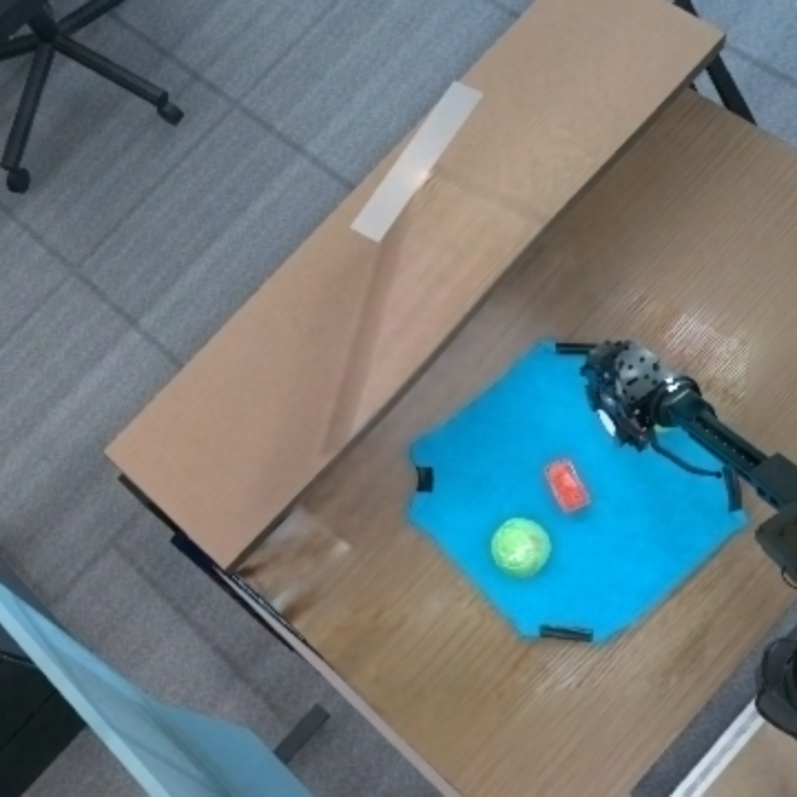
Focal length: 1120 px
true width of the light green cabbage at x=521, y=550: 2.4in
